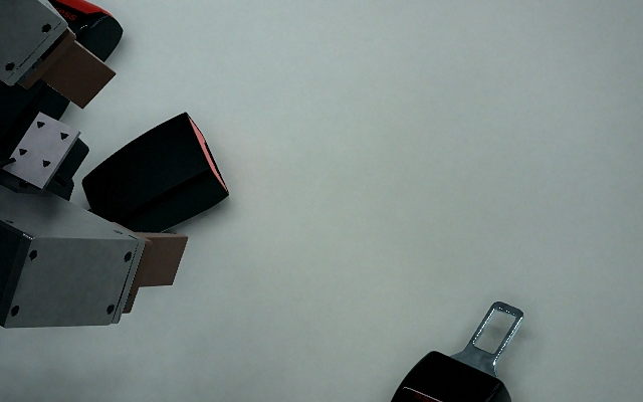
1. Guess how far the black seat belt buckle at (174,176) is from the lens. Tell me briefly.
That's 1149mm.
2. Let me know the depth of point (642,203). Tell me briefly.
Roughly 1092mm from the viewpoint.
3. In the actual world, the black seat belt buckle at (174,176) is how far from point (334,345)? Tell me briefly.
That's roughly 135mm.
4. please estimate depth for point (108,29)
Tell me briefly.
1240mm.
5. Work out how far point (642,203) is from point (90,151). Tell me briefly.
Around 331mm, point to point.
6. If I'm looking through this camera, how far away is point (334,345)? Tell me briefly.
1100mm or so.
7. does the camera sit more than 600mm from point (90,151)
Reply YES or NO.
YES
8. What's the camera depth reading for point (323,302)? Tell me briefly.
Depth: 1117mm.
